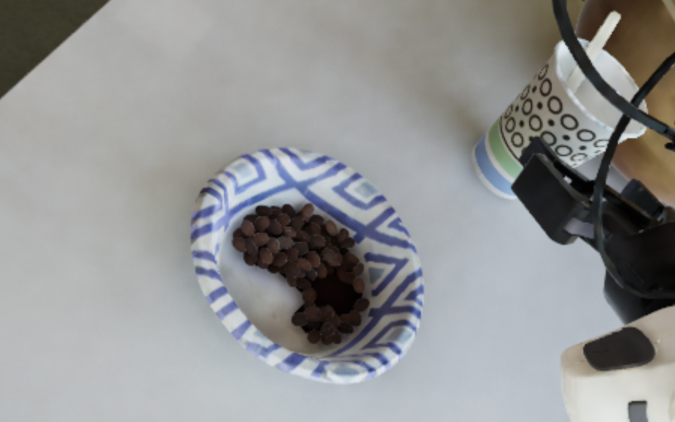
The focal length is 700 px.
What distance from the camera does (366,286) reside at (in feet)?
1.499

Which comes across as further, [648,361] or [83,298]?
[83,298]

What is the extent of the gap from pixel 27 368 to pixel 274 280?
151mm

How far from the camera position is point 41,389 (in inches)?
13.13

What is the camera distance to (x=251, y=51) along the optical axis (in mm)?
524

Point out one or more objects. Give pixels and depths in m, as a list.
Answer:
- patterned paper bowl (387, 272): 0.451 m
- coffee beans (292, 218): 0.455 m
- spoon (596, 48): 0.537 m

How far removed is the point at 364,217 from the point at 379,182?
0.223 ft

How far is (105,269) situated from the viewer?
38.1 cm

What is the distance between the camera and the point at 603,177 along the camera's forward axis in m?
0.335

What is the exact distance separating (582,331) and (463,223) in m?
0.126

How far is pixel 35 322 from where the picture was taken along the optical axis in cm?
34.8

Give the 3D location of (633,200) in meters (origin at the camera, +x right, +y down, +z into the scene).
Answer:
(0.214, -0.007, 0.518)

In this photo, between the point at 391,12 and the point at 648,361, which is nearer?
the point at 648,361

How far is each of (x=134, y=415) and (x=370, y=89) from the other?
326mm

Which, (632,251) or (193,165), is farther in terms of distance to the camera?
(193,165)

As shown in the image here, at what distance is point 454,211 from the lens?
21.59 inches

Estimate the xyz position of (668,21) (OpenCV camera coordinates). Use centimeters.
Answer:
(25.7, -14.7, 56.1)

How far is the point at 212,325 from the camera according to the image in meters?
0.396
